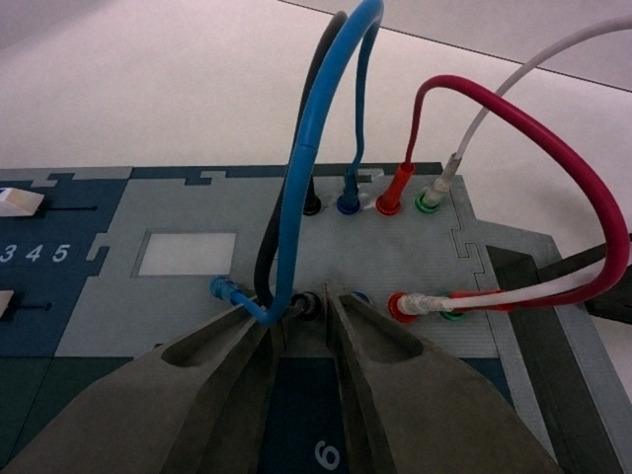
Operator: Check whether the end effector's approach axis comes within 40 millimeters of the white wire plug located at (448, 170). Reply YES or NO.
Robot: NO
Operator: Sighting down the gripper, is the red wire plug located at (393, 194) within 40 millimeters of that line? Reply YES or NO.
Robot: NO
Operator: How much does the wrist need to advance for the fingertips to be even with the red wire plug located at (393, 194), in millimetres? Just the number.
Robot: 28
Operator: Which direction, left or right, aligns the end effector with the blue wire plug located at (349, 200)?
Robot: right
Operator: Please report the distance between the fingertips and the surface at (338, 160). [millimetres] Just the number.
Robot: 192
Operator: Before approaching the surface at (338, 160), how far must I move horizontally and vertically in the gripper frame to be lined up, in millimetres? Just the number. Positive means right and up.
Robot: (30, 51)
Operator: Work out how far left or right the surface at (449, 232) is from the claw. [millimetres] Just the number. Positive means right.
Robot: 77
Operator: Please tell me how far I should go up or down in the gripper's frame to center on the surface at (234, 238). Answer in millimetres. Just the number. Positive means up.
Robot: 16
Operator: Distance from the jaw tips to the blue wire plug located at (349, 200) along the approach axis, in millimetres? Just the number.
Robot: 30
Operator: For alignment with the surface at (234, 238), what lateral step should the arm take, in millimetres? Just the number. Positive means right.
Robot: -42
